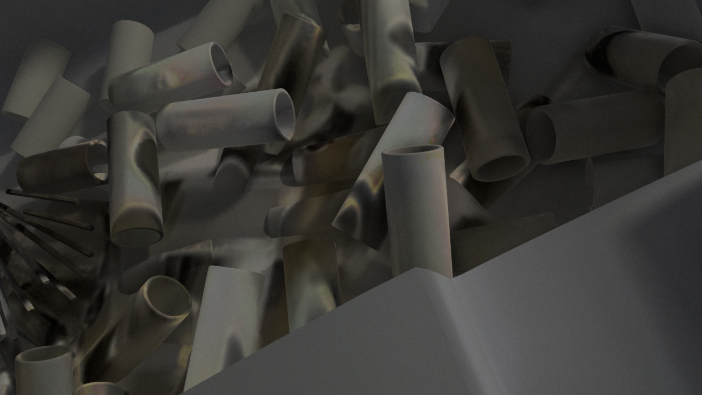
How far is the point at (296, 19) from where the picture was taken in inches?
8.7 in

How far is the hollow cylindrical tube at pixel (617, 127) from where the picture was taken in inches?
7.3 in

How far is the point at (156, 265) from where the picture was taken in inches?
9.3 in

